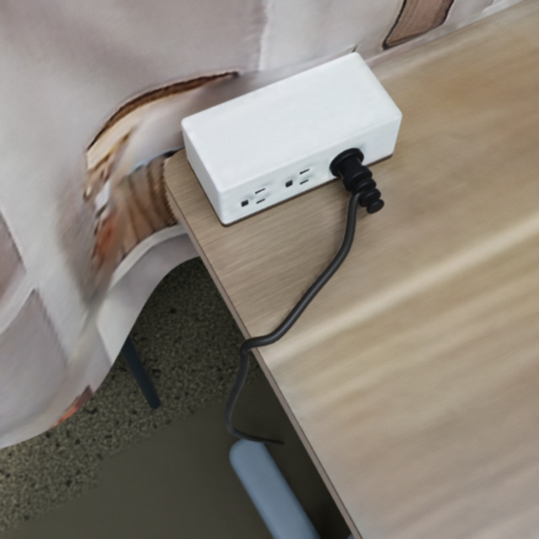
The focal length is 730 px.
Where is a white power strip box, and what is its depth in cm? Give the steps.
Pixel: (272, 152)
Opposite edges: (204, 194), (401, 118)
Size in the image = sqrt((401 - 204)^2 + (194 - 118)^2) = 211 px
Actual size ≈ 14.0 cm
Depth = focal length * actual size / size in the image = 730 * 14.0 / 211 = 48.4 cm
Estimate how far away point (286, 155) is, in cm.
47.2
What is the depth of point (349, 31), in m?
0.495
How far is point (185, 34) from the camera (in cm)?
43.4
